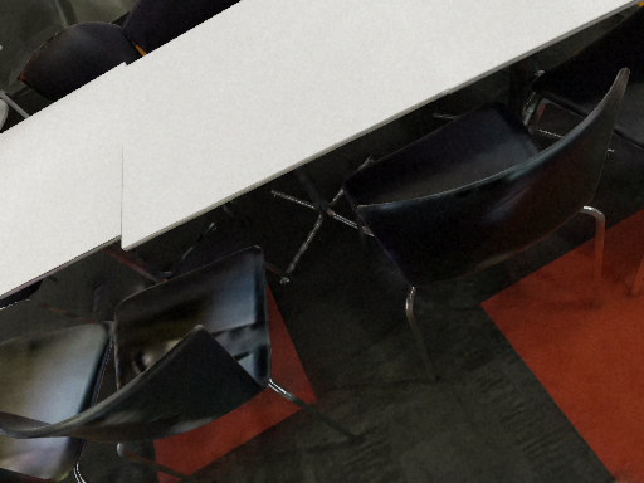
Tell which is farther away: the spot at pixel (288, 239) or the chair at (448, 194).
The spot at pixel (288, 239) is the farther one.
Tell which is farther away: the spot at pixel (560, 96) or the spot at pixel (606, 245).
The spot at pixel (606, 245) is the farther one.
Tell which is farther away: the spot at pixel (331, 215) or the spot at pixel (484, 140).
The spot at pixel (331, 215) is the farther one.
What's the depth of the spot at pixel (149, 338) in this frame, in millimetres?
Close to 1070 mm.
